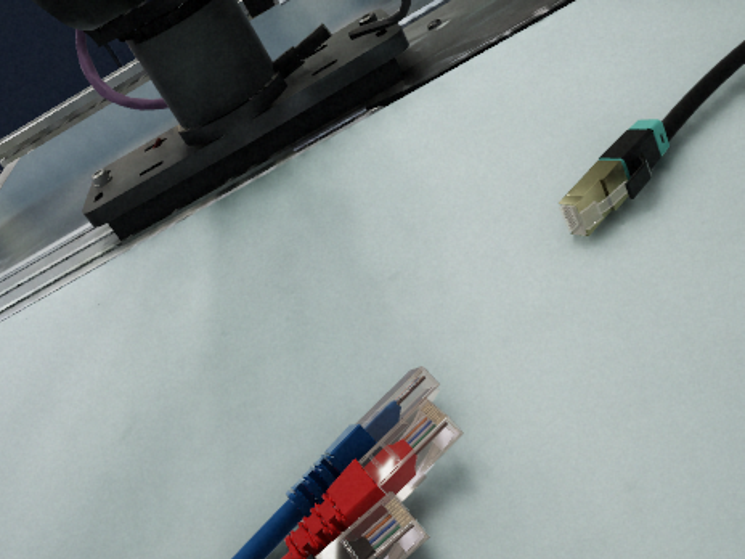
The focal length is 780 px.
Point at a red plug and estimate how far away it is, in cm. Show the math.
Location: (415, 445)
Edge pixels: (293, 557), (449, 416)
Apparent span = √((449 - 293)² + (557 - 416)²) = 210 px
Real span ≈ 4.5 cm
Depth = focal length × real span / apparent span = 780 × 4.5 / 210 = 16.7 cm
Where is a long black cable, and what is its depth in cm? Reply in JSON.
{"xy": [697, 90], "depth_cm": 24.3}
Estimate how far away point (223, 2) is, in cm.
39.9
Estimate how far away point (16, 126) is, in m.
1.832
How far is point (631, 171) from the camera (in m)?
0.227
